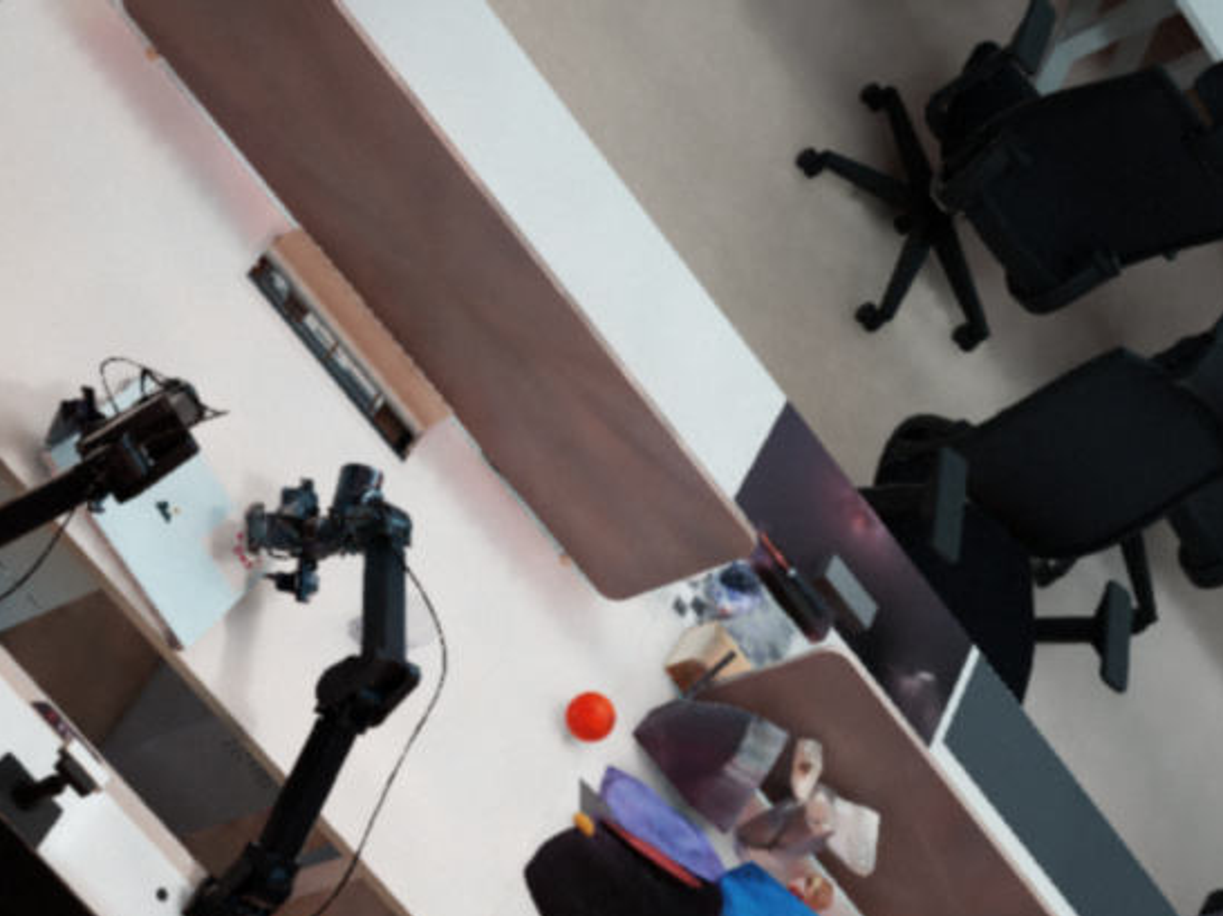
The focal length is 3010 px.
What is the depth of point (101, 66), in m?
4.259
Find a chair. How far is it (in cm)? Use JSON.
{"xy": [941, 543], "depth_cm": 576.0}
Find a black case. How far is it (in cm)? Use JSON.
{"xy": [811, 623], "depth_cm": 509.6}
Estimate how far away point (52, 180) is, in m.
4.128
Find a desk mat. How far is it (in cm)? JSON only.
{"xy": [1040, 816], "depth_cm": 550.5}
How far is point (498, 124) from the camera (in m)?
4.893
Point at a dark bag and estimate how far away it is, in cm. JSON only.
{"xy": [717, 751], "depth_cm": 464.8}
